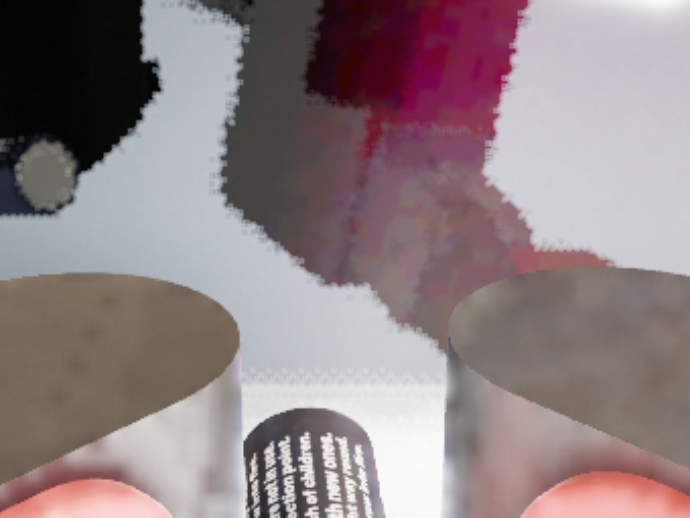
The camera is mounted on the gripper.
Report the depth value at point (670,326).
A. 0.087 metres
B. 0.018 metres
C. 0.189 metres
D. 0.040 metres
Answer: A.
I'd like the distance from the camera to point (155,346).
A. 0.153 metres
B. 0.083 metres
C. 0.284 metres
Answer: B.
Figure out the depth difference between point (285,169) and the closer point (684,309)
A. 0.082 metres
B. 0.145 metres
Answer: A.
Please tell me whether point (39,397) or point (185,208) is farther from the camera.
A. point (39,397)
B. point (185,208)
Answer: B.
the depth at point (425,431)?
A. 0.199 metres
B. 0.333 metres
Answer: A.
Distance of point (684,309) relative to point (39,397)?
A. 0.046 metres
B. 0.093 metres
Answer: A.
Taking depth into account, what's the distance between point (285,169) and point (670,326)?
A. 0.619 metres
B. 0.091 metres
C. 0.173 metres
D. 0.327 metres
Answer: B.
